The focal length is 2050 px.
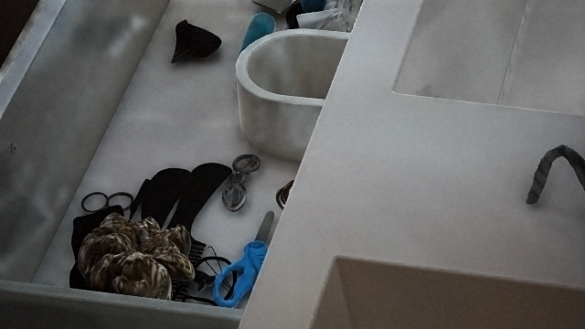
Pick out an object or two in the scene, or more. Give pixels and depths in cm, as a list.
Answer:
- brown patterned scrunchie (147, 265): 177.5 cm
- black comb (153, 207): 191.4 cm
- grey cloth (544, 166): 149.8 cm
- small clip (238, 189): 192.5 cm
- blue scissors (253, 253): 185.1 cm

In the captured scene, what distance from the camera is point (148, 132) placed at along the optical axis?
201.1 centimetres

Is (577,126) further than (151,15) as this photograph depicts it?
No

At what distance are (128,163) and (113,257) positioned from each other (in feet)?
0.694

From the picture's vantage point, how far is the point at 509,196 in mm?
1513

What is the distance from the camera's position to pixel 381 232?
1488 millimetres

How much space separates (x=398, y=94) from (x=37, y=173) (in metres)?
0.389

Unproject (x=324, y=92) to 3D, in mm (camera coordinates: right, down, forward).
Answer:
(32, -72, 2043)

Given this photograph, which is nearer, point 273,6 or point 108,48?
point 108,48

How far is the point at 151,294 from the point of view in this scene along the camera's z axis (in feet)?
5.814

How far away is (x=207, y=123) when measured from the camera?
2016 millimetres

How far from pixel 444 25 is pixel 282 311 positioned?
40.2cm

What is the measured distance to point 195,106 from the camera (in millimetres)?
2039

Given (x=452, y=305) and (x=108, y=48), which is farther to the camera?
(x=108, y=48)

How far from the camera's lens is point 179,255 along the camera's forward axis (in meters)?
1.805

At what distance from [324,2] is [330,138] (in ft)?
1.765

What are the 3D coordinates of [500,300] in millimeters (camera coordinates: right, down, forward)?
(147, 96, 1445)

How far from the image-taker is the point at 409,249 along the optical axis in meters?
1.473
